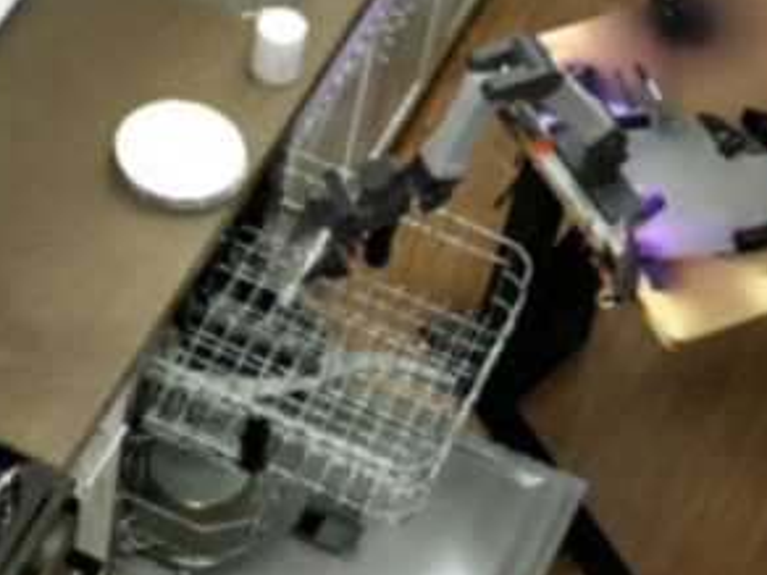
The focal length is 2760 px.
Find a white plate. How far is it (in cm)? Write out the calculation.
Position in the image: (211, 156)
Endpoints: (115, 149), (244, 149)
Apparent span = 244 - 115 = 129 px
Real span ≈ 20.3 cm
Distance = focal length · real span / apparent span = 2760 · 20.3 / 129 = 434.3 cm
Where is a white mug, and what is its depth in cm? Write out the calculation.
Position in the image: (271, 38)
Endpoints: (276, 83), (282, 8)
Apparent span = √((282 - 276)² + (83 - 8)²) = 75 px
Real span ≈ 12.0 cm
Distance = focal length · real span / apparent span = 2760 · 12.0 / 75 = 441.6 cm
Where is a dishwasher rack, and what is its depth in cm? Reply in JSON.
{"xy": [376, 366], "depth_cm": 455.0}
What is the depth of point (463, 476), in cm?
489.6
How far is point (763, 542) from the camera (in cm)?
508.6
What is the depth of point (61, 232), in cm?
425.9
